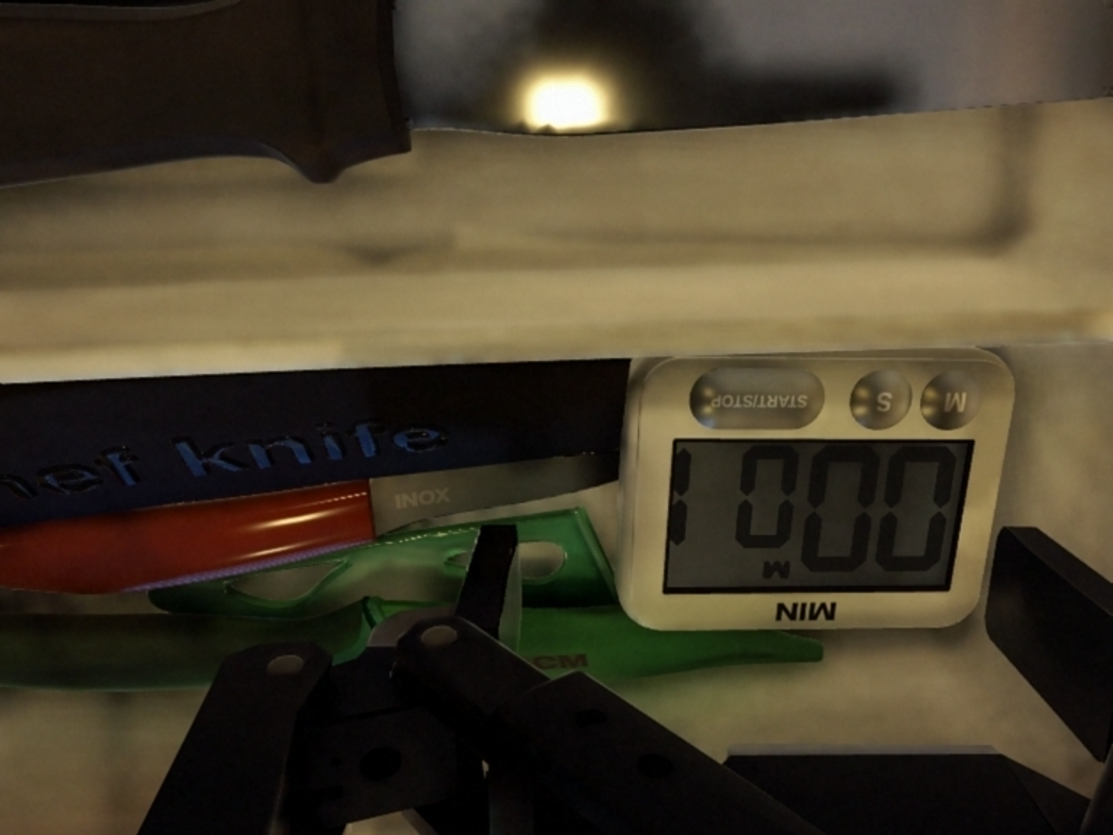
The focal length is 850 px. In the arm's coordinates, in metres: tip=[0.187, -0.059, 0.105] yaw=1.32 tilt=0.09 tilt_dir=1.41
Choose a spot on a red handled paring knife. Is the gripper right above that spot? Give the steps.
Red handled paring knife: at (106, 541)
Going straight down, the gripper lands at: (729, 524)
Error right in the picture ≈ -0.130 m
Error up in the picture ≈ -0.002 m
Picture right, in the arm's axes = (cos(yaw), sin(yaw)) = (cos(1.32), sin(1.32)) = (0.248, 0.969)
Picture up, in the arm's axes = (-sin(yaw), cos(yaw)) = (-0.969, 0.248)
Move = error right × picture right + error up × picture up = -0.130 × (0.248, 0.969) + (-0.002) × (-0.969, 0.248) = (-0.030, -0.126) m
Goal = tip + move = (0.187, -0.059) + (-0.030, -0.126) = (0.157, -0.185) m
Distance to move = √((-0.030)² + (-0.126)²) = 0.130 m
Lined up (within 0.02 m)? 0.130 ≥ 0.02, so no
